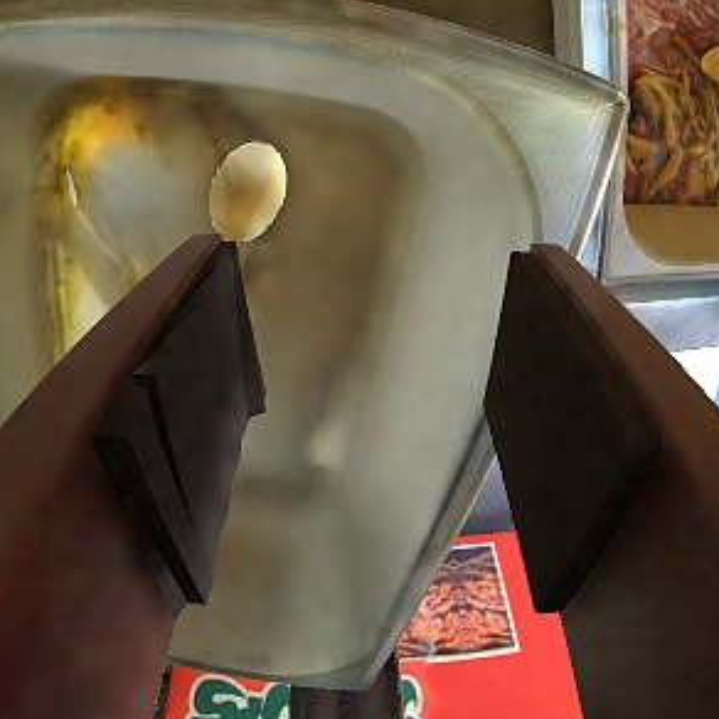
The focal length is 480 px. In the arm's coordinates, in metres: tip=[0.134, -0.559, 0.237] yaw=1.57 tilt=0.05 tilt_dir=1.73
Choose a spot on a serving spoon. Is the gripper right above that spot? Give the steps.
Serving spoon: at (245, 183)
Where the gripper would land: (354, 135)
Error right in the image ≈ -0.059 m
Error up in the image ≈ -0.024 m
Image right, in the arm's axes = (cos(yaw), sin(yaw)) = (cos(1.57), sin(1.57)) = (0.001, 1.000)
Image up, in the arm's axes = (-sin(yaw), cos(yaw)) = (-1.000, 0.001)
Move = error right × image right + error up × image up = -0.059 × (0.001, 1.000) + (-0.024) × (-1.000, 0.001) = (0.024, -0.059) m
Goal = tip + move = (0.134, -0.559) + (0.024, -0.059) = (0.158, -0.618) m
Distance to move = √(0.024² + (-0.059)²) = 0.064 m
Lined up (within 0.02 m)? 0.064 ≥ 0.02, so no
